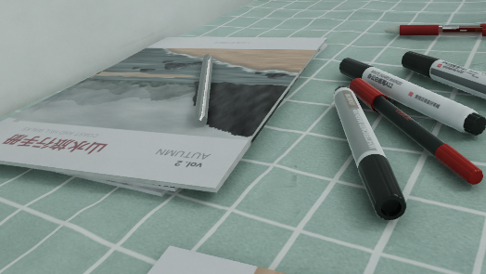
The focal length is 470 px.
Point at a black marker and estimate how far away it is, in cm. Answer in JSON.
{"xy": [408, 127], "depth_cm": 29.5}
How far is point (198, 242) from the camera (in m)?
0.23
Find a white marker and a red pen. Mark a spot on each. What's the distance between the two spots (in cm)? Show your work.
White marker: at (465, 115), depth ≈ 29.0 cm
Red pen: at (446, 32), depth ≈ 47.2 cm
Gap in the image plane ≈ 9.5 cm
Depth gap = 47.2 − 29.0 = 18.2 cm
Distance = √(gap in the image plane² + depth gap²) = √(9.5² + 18.2²) = 20.5 cm
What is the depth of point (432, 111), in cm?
31.1
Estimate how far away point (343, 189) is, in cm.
25.9
